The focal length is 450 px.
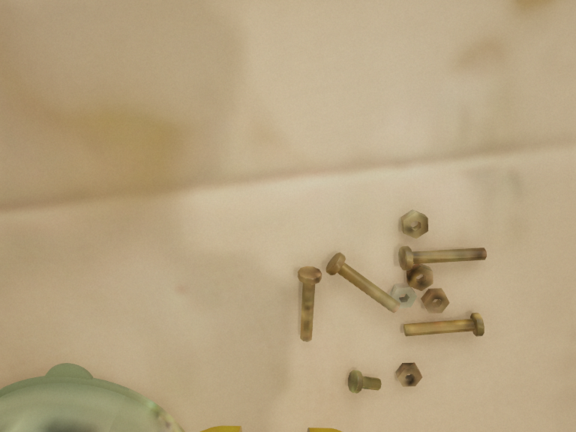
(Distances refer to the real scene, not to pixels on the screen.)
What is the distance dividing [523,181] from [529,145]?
10 mm

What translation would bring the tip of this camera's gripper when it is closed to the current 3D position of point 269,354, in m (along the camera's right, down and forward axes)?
(-0.003, 0.000, 0.058)

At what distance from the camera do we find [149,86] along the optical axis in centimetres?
11.6

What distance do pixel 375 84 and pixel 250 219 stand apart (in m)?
0.050

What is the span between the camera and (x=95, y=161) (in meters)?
0.122

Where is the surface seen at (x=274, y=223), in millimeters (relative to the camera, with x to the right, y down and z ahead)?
(-4, 2, 129)

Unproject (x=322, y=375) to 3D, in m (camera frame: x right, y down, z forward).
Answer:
(0.011, 0.051, 0.146)

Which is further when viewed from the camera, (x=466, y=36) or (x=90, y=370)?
(x=90, y=370)

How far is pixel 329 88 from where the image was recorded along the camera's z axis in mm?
117

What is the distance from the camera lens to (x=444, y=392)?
0.490 feet

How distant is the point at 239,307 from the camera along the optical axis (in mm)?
138

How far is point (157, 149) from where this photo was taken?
122 mm

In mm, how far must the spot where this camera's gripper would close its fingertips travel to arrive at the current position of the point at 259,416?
70

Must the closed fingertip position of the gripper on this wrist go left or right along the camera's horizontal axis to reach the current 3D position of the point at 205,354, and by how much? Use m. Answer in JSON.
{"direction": "left", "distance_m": 0.023}

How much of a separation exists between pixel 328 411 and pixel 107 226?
92 mm

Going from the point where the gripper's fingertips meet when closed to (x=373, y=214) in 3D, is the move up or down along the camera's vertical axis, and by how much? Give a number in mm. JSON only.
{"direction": "up", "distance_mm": 45}

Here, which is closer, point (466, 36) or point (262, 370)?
point (466, 36)

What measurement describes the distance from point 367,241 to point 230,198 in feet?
0.135

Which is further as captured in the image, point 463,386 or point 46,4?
point 463,386

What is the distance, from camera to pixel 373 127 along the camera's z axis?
120mm

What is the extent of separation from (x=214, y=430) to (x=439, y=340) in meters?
0.087

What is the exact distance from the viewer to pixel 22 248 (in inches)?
5.14

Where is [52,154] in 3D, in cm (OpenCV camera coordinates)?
(-6.3, -1.7, 12.2)

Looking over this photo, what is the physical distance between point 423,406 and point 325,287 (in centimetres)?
5.6

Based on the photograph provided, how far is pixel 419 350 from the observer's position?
144 mm
